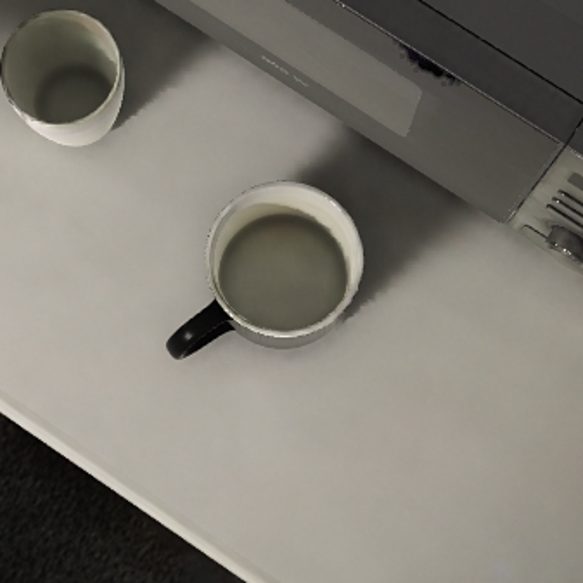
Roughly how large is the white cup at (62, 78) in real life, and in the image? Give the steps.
Physical span ≈ 7.2 cm
Endpoints: (22, 119), (110, 31)
Span in the image = √((110 − 22)² + (119 − 31)²) = 124 px
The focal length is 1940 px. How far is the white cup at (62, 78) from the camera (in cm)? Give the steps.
Distance from the camera = focal length × physical span / span in the image = 1940 × 7.2 / 124 = 112.6 cm
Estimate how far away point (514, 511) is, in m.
1.17
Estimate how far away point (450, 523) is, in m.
1.18
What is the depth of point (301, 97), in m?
1.22
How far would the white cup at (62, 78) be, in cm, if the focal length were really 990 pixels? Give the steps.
Distance from the camera = focal length × physical span / span in the image = 990 × 7.2 / 124 = 57.5 cm
